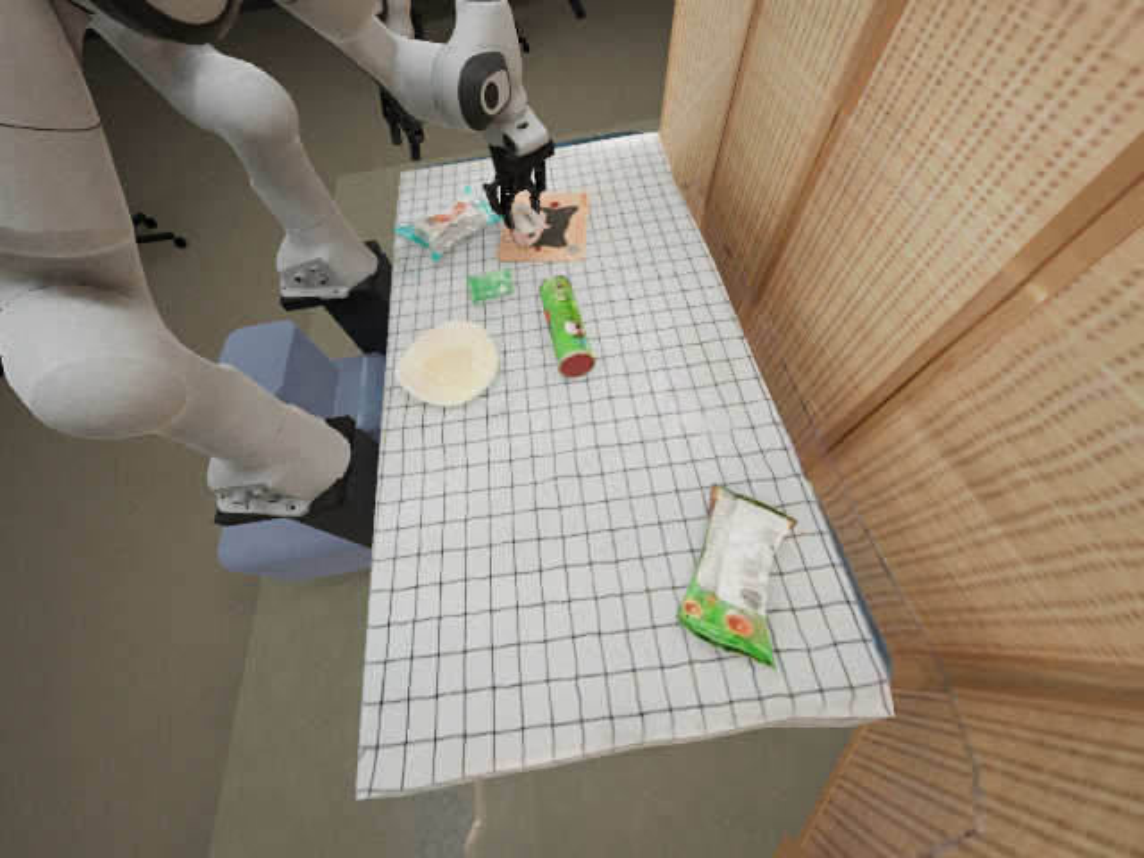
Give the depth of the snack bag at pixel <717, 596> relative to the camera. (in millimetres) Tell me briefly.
531 millimetres, roughly.

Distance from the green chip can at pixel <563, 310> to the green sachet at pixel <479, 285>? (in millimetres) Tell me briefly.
They're about 258 millimetres apart.

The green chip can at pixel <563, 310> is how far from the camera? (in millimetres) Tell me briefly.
It's about 742 millimetres away.

